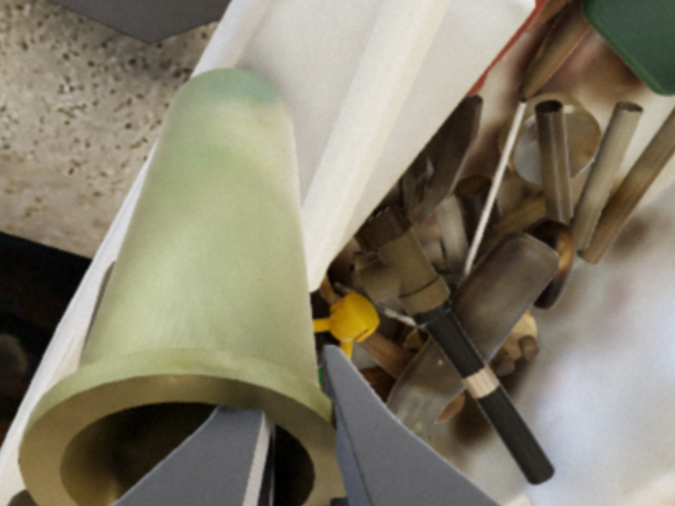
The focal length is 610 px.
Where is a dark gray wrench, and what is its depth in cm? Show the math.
Pixel: (526, 258)
Edge pixels: (471, 269), (527, 311)
Span in the image = √((527 − 471)² + (311 − 269)²) = 70 px
Actual span ≈ 4.1 cm
Depth = focal length × actual span ÷ span in the image = 610 × 4.1 ÷ 70 = 35.7 cm
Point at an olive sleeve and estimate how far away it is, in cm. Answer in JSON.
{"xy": [196, 301], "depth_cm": 9.9}
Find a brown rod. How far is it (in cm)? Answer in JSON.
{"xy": [647, 168], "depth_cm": 36.9}
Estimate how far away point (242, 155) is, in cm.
14.0
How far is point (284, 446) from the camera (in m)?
0.115
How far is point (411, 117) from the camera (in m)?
0.197
